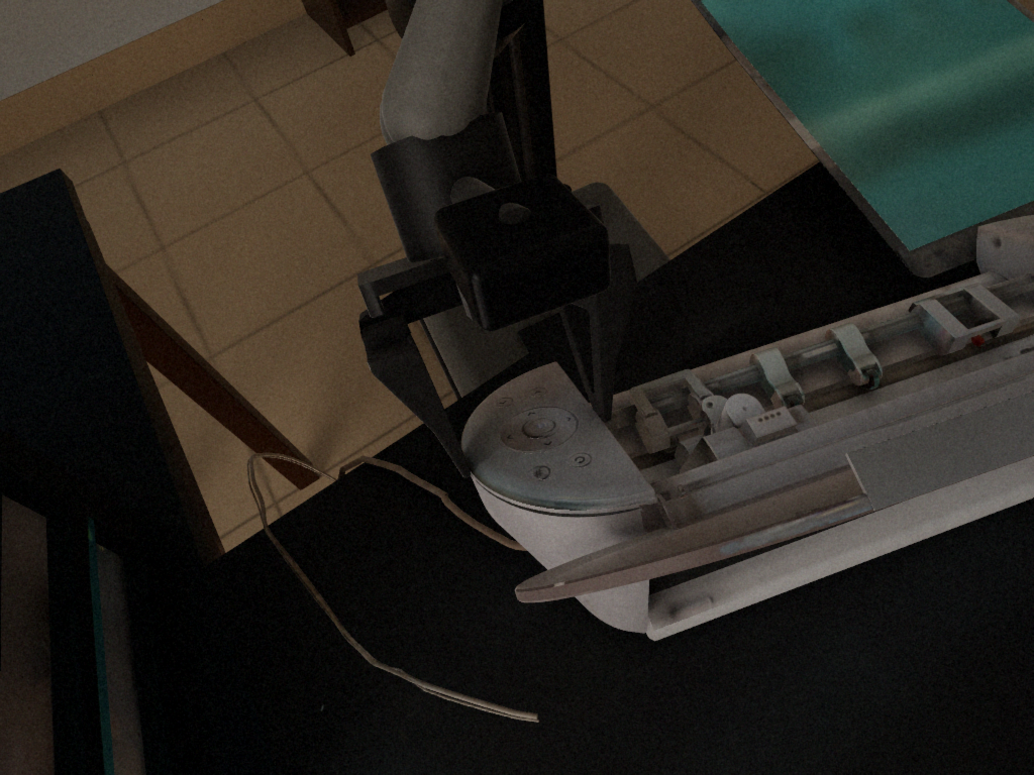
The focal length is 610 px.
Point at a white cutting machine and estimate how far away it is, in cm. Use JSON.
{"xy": [951, 402], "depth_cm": 27.5}
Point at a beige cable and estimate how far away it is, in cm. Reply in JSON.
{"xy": [371, 460], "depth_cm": 40.8}
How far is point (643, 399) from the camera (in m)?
0.35
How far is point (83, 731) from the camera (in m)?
0.28
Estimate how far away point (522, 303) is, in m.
0.17
